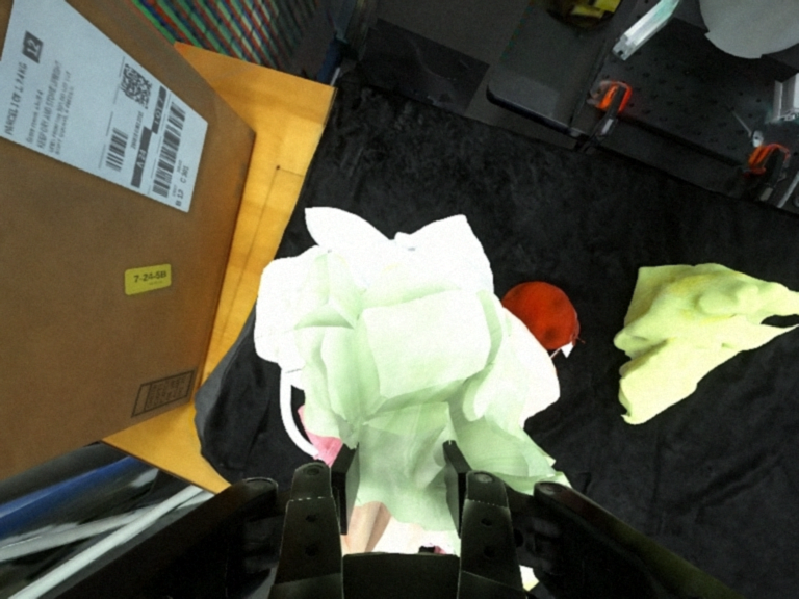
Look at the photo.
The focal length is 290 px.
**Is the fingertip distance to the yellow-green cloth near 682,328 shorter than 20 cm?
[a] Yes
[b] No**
b

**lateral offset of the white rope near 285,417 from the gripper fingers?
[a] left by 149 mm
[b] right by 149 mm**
a

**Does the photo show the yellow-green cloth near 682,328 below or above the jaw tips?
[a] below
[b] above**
b

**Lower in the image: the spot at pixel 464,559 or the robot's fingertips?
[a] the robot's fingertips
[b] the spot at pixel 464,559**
b

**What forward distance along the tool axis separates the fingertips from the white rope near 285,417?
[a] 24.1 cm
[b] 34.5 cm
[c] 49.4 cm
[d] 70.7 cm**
a

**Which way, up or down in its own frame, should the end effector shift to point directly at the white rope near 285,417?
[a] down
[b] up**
a

